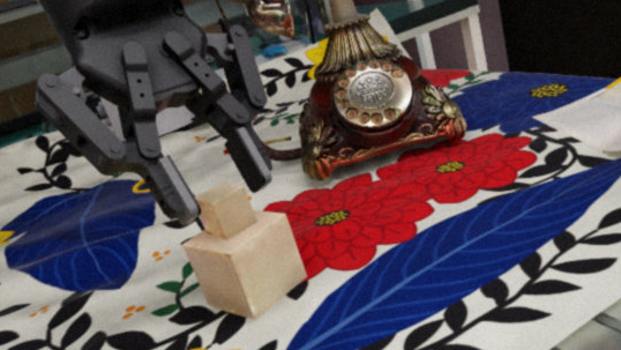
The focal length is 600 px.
Looking through the camera, the rotary phone at x=350, y=84 is about 0.625 metres away.
From the viewpoint of this photo, the large wooden cube at x=263, y=265 is 0.443 metres away.
Looking through the camera, the spot at pixel x=81, y=129 is about 0.328 metres away.
The segment joining the rotary phone at x=350, y=84 and the spot at pixel x=206, y=21 has a length of 1.486 metres.
Of the spot at pixel x=147, y=147 and the spot at pixel x=330, y=248, the camera is closer to the spot at pixel x=147, y=147.
In the real scene, the spot at pixel x=147, y=147 and the large wooden cube at x=263, y=265 are separated by 0.144 metres, point to point.
For the spot at pixel x=206, y=21 versus the spot at pixel x=532, y=258, the deeper object is the spot at pixel x=206, y=21.
